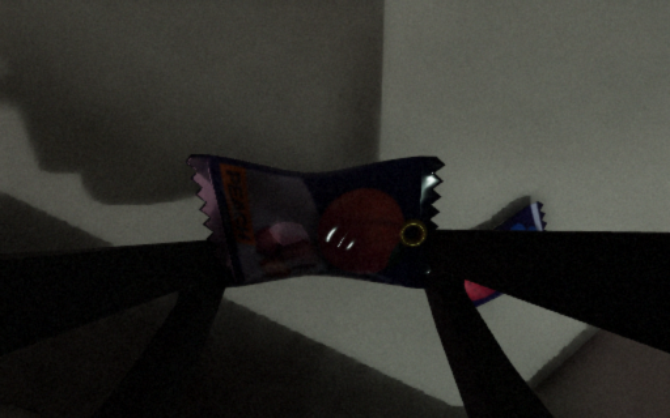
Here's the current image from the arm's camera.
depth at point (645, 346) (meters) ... 0.129
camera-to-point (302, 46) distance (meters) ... 0.107
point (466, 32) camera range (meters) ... 0.105
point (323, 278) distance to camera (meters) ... 0.140
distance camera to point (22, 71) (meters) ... 0.111
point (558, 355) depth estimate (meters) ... 0.154
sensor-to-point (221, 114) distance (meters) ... 0.115
